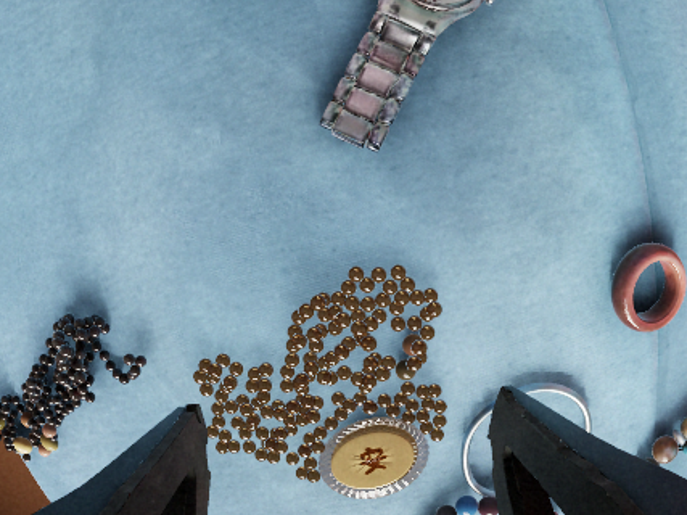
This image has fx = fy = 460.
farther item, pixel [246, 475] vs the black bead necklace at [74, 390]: pixel [246, 475]
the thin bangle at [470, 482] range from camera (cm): 14.2
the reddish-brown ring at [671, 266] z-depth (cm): 12.3
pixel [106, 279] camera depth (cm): 12.9
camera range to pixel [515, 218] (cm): 12.7
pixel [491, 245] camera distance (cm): 12.9
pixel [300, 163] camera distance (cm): 12.3
